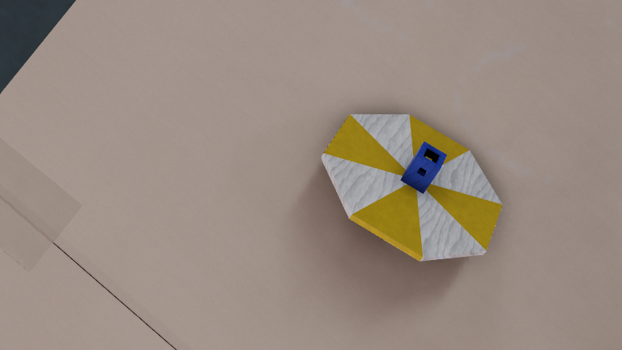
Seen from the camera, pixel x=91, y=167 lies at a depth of 50.5cm.
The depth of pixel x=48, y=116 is 50.8cm.
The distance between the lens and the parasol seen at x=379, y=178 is 46.2cm.
